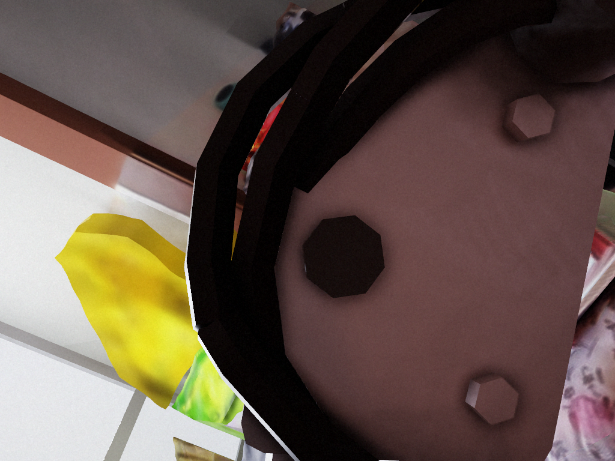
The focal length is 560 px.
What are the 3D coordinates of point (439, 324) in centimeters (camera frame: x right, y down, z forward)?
(1.6, 1.1, 6.8)

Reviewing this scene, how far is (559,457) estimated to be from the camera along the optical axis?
0.52m

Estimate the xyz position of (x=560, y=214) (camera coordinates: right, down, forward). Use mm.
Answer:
(32, -2, 70)

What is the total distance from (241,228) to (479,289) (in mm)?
30

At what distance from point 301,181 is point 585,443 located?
539mm

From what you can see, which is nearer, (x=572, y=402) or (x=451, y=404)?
(x=451, y=404)

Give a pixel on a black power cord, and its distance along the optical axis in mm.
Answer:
(263,192), 62 mm

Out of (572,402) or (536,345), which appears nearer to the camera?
(536,345)

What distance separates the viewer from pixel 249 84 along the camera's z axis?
0.224 feet

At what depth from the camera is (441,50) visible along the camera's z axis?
62mm

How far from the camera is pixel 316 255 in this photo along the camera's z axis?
0.214 ft

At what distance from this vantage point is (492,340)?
0.225 feet

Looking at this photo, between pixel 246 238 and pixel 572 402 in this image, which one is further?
pixel 572 402

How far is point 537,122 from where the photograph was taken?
67mm

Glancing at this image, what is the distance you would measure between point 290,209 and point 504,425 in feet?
0.12

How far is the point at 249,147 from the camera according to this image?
0.07 m

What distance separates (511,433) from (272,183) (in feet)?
0.14

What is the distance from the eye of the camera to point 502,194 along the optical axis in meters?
0.07
